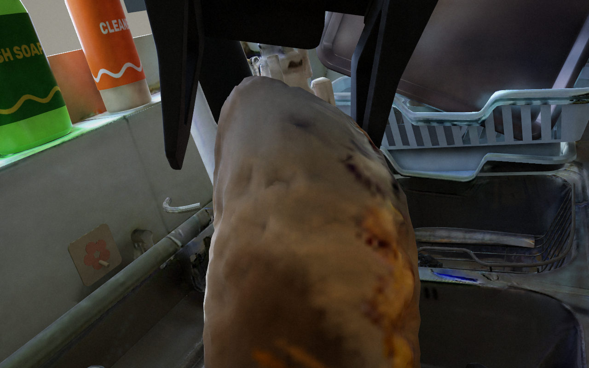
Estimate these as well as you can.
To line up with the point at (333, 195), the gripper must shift right.
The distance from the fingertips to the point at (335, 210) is 1.7 inches.
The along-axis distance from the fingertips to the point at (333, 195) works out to 0.5 inches.
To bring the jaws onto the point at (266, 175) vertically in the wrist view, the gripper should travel 1.9 inches up.
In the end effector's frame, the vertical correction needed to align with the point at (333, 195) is 1.7 inches up.
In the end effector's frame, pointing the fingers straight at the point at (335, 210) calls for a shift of 0.6 inches right and 1.6 inches up.
